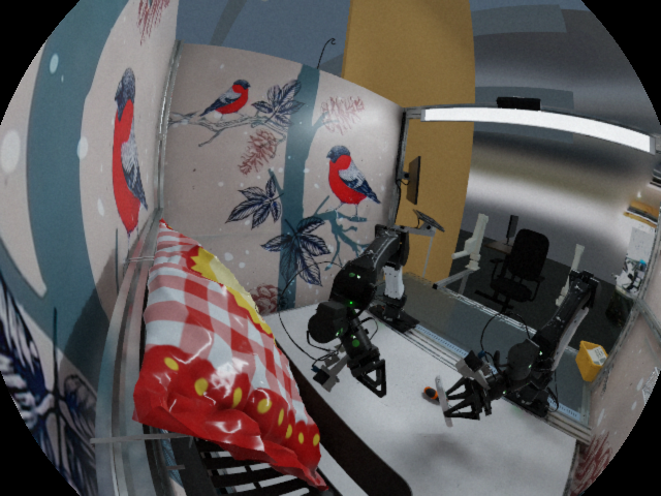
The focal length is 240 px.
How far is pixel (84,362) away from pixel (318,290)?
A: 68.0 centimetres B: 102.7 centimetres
B

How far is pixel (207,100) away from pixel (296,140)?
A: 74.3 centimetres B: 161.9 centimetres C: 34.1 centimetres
C

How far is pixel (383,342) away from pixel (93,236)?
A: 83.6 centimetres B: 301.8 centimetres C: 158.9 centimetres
A

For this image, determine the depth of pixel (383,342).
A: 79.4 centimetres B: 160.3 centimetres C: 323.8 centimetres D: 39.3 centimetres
A

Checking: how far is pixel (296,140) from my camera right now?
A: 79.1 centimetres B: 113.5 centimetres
A

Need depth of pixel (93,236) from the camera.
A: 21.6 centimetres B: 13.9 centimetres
B

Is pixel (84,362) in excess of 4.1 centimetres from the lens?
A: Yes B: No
A

